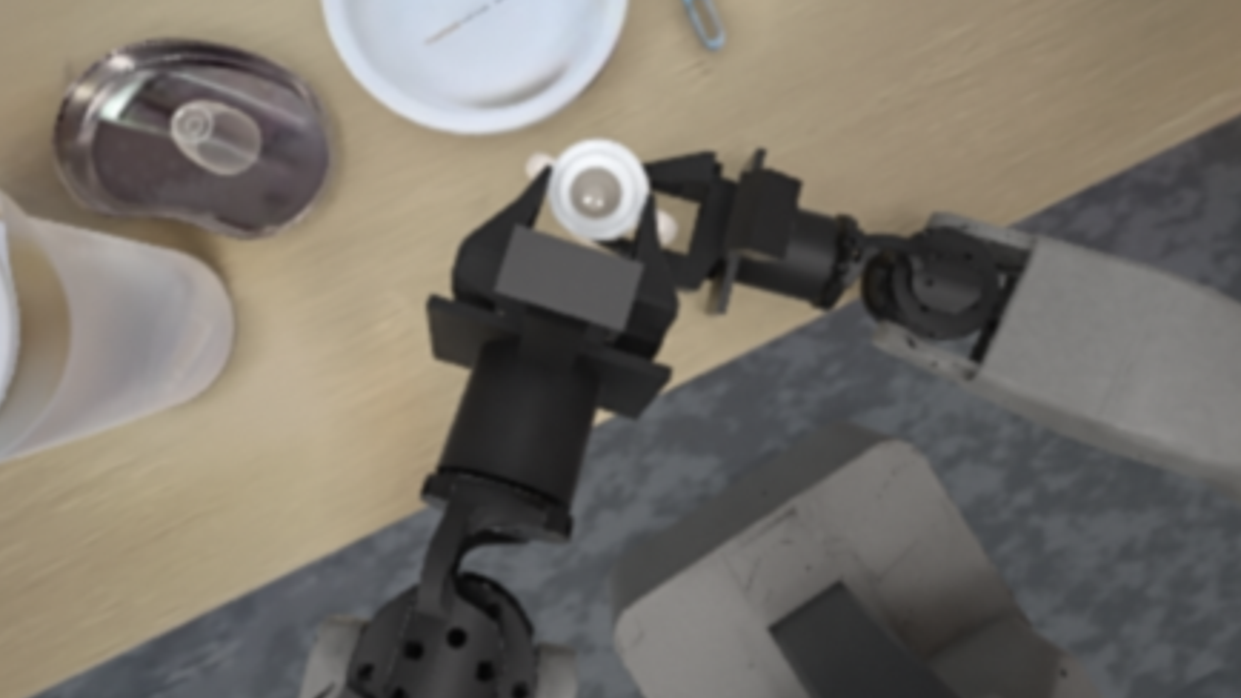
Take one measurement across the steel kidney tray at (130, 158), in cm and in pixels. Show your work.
Physical span ≈ 18.6 cm
Edges: (60, 112), (336, 159)
Apparent span = √((336 - 60)² + (159 - 112)²) = 280 px
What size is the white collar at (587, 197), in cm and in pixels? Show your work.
Physical span ≈ 4.8 cm
Edges: (563, 223), (631, 154)
Apparent span = √((631 - 563)² + (223 - 154)²) = 97 px
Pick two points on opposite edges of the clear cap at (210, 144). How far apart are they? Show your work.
Physical span ≈ 4.2 cm
Edges: (200, 165), (228, 109)
Apparent span = √((228 - 200)² + (165 - 109)²) = 63 px
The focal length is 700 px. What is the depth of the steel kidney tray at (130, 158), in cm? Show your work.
Distance from the camera = focal length · physical span / apparent span = 700 · 18.6 / 280 = 46.5 cm
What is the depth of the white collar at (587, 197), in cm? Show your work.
Distance from the camera = focal length · physical span / apparent span = 700 · 4.8 / 97 = 34.6 cm
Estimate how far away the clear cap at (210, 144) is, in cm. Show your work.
Distance from the camera = focal length · physical span / apparent span = 700 · 4.2 / 63 = 46.7 cm
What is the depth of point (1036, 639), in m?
0.877
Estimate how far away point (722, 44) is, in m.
0.501
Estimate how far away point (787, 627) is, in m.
0.916
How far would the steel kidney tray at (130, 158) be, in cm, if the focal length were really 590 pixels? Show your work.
Distance from the camera = focal length · physical span / apparent span = 590 · 18.6 / 280 = 39.2 cm
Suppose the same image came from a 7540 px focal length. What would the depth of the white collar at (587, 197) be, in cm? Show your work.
Distance from the camera = focal length · physical span / apparent span = 7540 · 4.8 / 97 = 373.1 cm
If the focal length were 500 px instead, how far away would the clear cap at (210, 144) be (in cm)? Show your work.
Distance from the camera = focal length · physical span / apparent span = 500 · 4.2 / 63 = 33.3 cm
